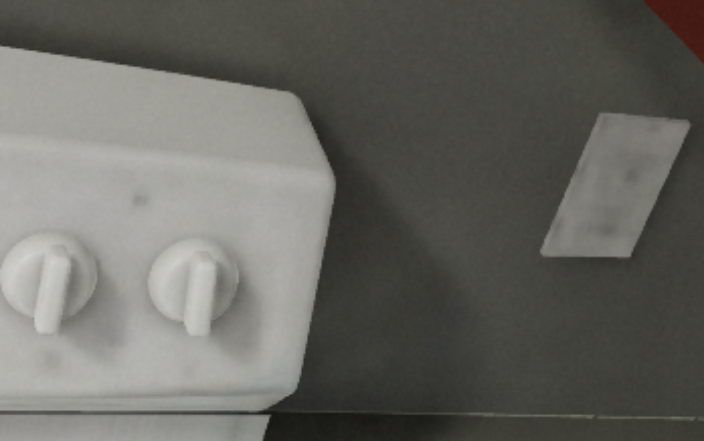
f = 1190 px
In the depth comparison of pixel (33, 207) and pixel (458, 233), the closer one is pixel (33, 207).
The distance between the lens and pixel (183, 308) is 59 centimetres.
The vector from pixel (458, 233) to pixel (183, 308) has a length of 25 centimetres.
